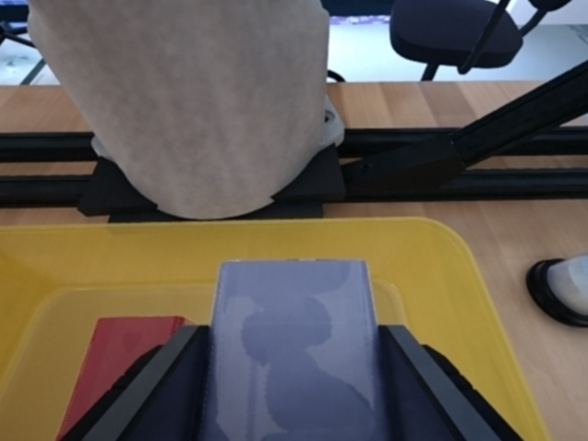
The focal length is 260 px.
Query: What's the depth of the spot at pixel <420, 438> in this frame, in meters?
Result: 0.047 meters
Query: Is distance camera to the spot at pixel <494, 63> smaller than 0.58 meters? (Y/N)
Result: N
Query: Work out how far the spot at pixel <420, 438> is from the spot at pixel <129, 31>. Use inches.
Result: 5.4 inches
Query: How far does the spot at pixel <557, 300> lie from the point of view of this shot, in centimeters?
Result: 16.1 centimeters
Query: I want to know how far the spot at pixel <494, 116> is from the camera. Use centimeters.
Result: 16.1 centimeters
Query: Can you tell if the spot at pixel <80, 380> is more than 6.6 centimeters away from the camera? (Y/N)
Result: Y
